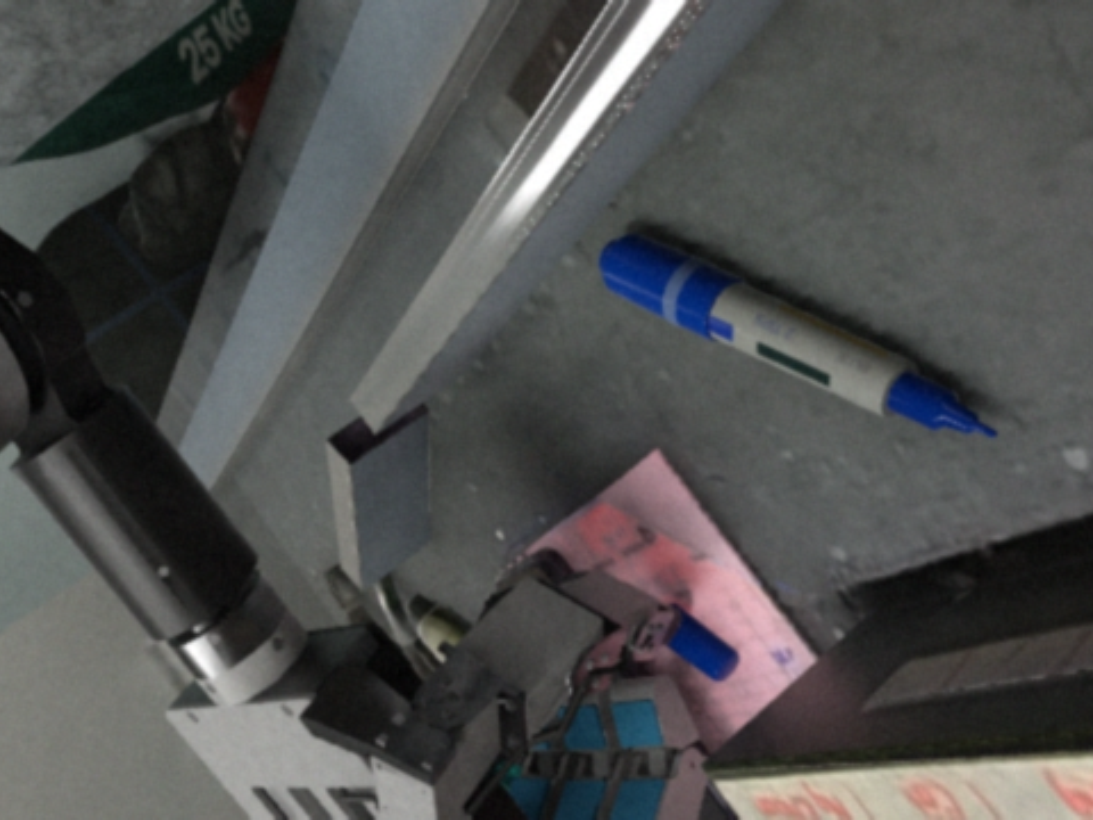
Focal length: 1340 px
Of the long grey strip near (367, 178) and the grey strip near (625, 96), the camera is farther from the long grey strip.
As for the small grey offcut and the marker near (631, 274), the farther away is the small grey offcut.
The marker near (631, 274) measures 1.7 centimeters across.
